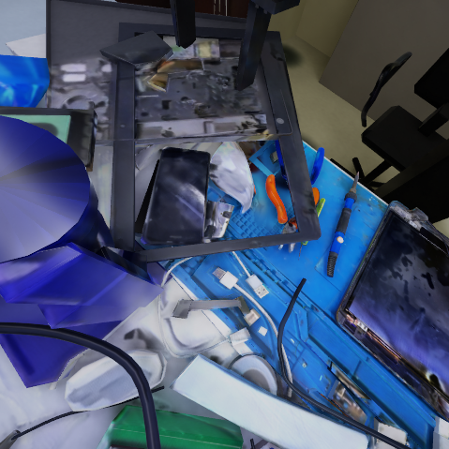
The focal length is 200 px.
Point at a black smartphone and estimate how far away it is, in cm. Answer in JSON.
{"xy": [181, 168], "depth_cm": 25.6}
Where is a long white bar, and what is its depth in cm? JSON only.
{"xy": [236, 390], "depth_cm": 17.6}
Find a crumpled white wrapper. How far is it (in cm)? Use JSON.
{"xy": [231, 155], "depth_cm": 28.7}
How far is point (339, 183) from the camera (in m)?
0.34
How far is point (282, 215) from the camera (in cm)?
26.6
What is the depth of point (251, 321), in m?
0.22
